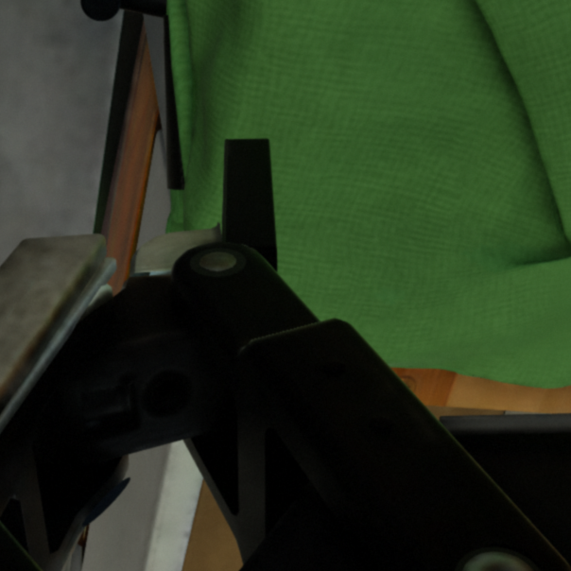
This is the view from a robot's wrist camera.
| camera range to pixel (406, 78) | 0.240 m. |
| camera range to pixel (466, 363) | 0.289 m. |
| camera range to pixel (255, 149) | 0.157 m. |
